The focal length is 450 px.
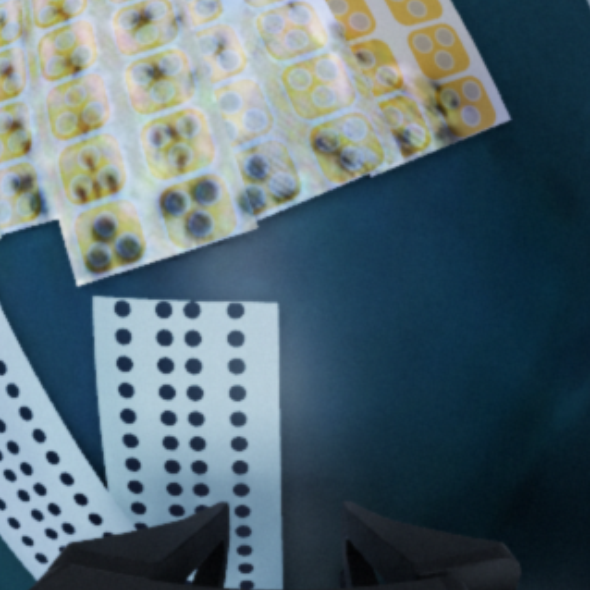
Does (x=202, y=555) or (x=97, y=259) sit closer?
(x=202, y=555)

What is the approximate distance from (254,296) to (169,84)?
9.8 cm

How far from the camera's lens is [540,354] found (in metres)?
0.208

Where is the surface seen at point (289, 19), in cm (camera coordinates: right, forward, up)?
(-0.2, 17.6, 12.3)

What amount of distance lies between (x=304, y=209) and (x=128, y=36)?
0.112 metres

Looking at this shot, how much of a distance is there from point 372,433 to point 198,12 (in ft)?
0.681

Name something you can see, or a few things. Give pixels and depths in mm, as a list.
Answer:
- white dot sheet [41, 467]: 184 mm

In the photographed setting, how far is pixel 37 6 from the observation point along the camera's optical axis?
0.529 ft

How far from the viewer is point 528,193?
20.0 centimetres

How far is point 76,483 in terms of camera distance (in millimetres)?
186

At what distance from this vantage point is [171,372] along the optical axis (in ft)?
0.613

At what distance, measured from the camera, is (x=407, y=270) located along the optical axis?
0.643ft

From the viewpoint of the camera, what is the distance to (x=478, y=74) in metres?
0.189

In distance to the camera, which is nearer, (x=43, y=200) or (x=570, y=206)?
(x=43, y=200)

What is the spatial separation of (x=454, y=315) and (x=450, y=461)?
7.4cm

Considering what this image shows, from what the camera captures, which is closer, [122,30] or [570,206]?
[122,30]

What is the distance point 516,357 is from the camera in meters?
0.206

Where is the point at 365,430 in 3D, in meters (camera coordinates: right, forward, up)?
(0.032, 0.200, -0.062)
